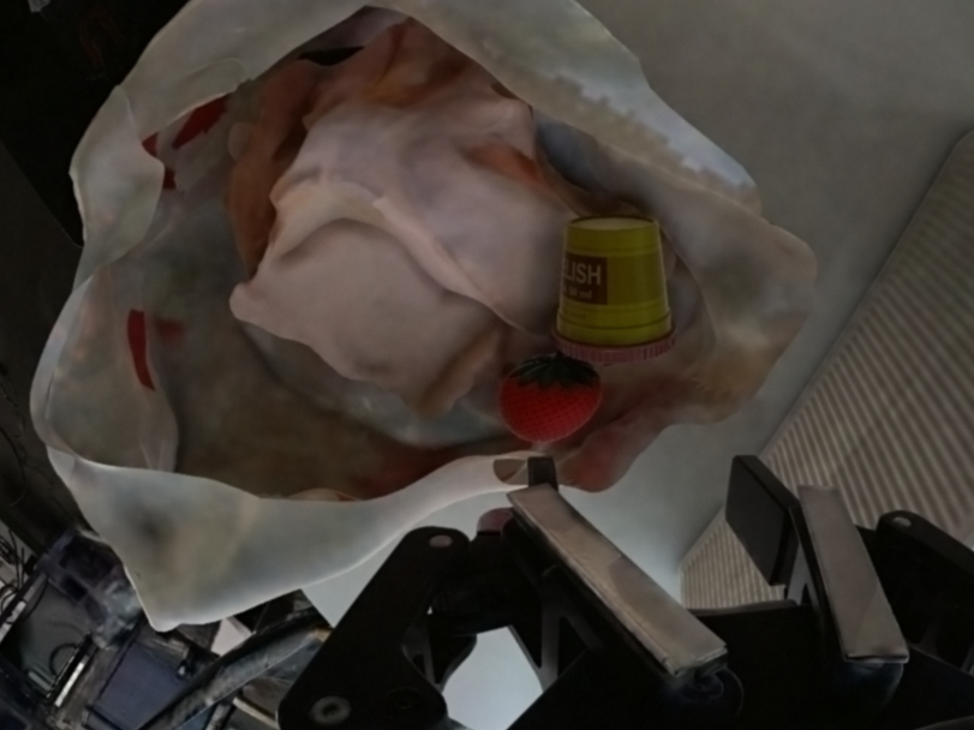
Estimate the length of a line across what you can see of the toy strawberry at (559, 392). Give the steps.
Physical size ≈ 4.6 cm
Edges: (500, 415), (600, 377)
Apparent size = √((600 - 500)² + (415 - 377)²) = 107 px
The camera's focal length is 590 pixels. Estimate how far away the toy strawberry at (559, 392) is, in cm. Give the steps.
Depth = focal length · physical size / apparent size = 590 · 4.6 / 107 = 25.4 cm
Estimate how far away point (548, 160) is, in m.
0.235
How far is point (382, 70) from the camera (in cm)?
20.1
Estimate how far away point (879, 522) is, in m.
0.121
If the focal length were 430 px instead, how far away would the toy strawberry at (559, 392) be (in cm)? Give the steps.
Depth = focal length · physical size / apparent size = 430 · 4.6 / 107 = 18.5 cm
